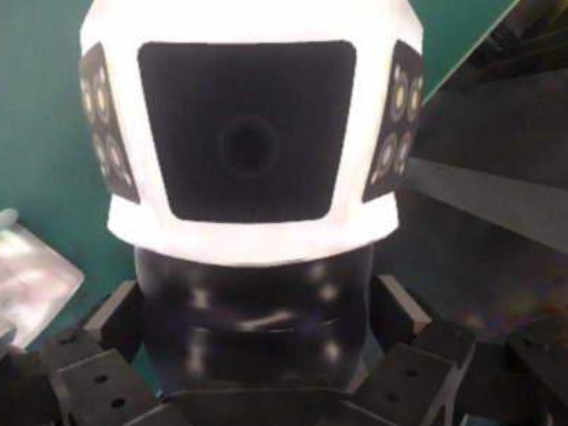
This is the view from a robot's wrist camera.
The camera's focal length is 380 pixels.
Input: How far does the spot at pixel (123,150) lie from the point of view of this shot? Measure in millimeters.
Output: 90mm
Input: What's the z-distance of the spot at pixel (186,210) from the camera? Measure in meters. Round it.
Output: 0.09m
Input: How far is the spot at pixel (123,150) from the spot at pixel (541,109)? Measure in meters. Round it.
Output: 0.44m
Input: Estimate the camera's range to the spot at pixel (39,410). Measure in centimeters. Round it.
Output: 9cm
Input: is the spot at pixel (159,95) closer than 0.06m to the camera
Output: No
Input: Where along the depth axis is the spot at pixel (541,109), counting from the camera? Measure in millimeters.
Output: 400mm
